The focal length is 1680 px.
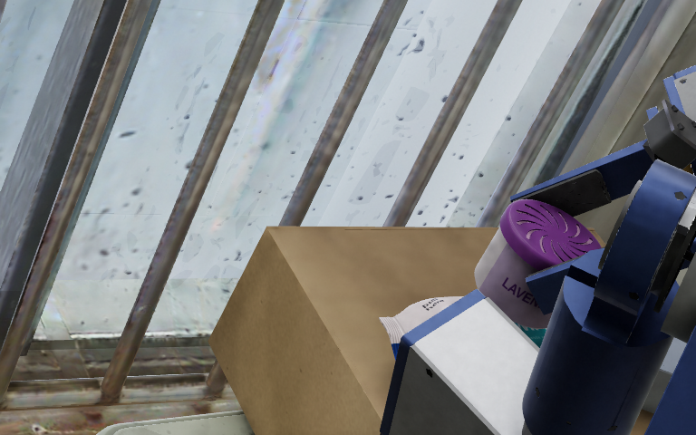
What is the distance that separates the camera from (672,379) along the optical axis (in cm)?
53.1

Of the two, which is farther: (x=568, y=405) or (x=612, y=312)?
(x=568, y=405)

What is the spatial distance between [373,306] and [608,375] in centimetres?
42.7

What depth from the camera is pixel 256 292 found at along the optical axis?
1041 mm

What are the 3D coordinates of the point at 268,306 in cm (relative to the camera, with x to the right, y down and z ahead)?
(-4.9, 5.5, 103.0)

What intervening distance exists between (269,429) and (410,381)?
13.33 inches

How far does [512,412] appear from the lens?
67.5cm

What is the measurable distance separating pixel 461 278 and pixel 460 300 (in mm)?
370

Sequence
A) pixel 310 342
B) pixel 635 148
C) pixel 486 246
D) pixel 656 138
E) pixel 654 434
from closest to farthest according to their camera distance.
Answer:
pixel 654 434
pixel 656 138
pixel 635 148
pixel 310 342
pixel 486 246

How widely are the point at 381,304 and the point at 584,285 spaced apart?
16.97 inches

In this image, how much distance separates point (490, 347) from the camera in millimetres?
694

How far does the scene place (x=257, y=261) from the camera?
104.1 cm

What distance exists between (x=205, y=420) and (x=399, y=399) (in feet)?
1.120

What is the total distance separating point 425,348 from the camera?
2.264 feet

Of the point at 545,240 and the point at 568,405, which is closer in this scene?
the point at 568,405

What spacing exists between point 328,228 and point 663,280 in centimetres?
51.9

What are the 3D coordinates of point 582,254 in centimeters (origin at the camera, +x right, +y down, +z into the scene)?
(12.8, 2.0, 91.5)

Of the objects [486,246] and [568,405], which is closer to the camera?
[568,405]

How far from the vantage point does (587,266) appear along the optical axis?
0.599 meters

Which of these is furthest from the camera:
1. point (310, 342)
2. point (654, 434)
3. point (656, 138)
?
point (310, 342)

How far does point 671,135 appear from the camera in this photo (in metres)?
0.865

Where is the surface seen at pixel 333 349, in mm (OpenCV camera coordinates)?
(-8, 76, 973)

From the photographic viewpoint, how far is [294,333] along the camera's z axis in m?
1.006
